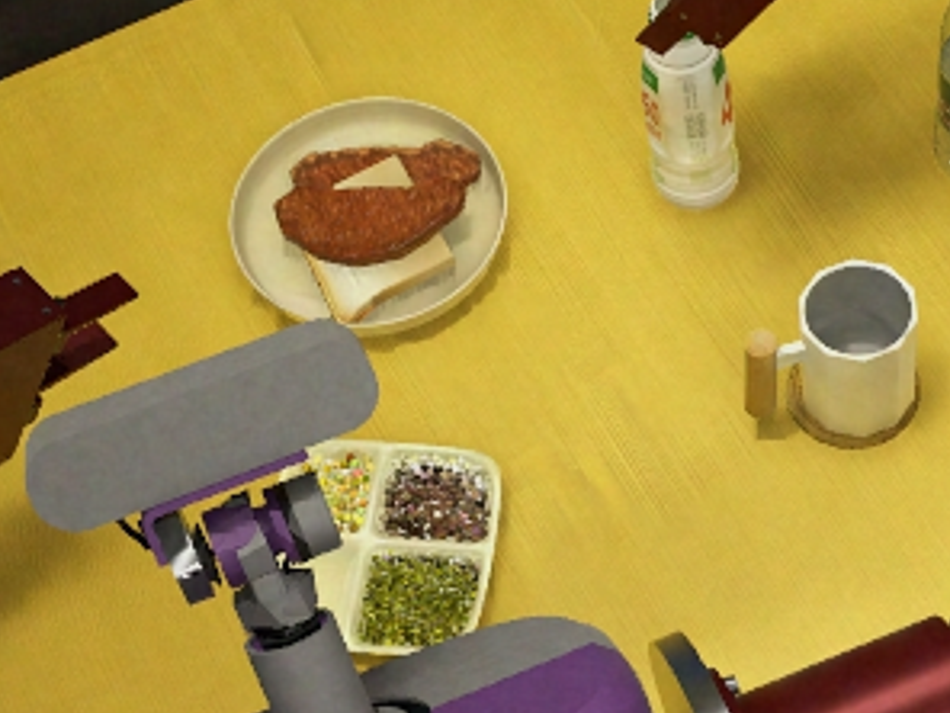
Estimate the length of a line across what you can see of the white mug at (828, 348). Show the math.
Actual span ~ 12.1 cm
Opposite edges: (745, 348), (917, 348)
Span in pixels = 917 - 745 = 172 px
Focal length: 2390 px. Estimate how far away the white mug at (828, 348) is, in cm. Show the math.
Depth = focal length * actual span / span in pixels = 2390 * 12.1 / 172 = 168.1 cm
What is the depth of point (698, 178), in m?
1.78
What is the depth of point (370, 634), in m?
1.65
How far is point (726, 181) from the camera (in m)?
1.80
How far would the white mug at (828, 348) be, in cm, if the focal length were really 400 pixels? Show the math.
Depth = focal length * actual span / span in pixels = 400 * 12.1 / 172 = 28.1 cm
